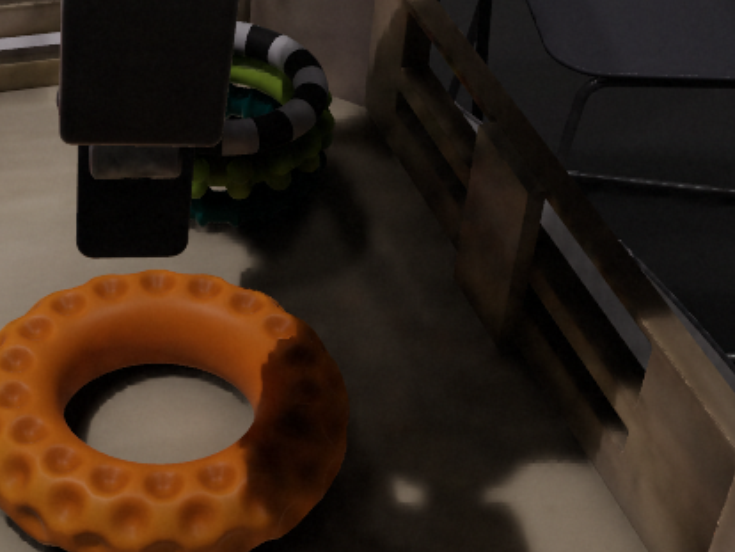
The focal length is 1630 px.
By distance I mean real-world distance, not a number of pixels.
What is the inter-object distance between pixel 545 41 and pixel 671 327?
146.1cm

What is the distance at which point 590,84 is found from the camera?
176.8 centimetres

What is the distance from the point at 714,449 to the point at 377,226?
14.8 centimetres

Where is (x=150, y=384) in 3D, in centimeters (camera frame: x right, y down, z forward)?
(-5.4, 2.7, 40.4)

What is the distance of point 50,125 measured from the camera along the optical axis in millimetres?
484

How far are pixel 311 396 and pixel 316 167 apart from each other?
98 millimetres

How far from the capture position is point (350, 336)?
1.394 feet

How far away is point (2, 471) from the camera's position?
354 millimetres

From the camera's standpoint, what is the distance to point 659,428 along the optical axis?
362mm

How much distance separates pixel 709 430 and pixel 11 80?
0.824ft

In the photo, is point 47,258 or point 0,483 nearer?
point 0,483

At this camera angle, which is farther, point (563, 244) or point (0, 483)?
point (563, 244)

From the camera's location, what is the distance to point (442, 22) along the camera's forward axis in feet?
1.483

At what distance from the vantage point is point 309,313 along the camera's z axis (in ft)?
1.412

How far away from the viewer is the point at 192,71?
26.7 cm

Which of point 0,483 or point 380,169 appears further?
point 380,169

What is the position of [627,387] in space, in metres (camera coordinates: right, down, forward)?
(0.060, 0.026, 0.376)
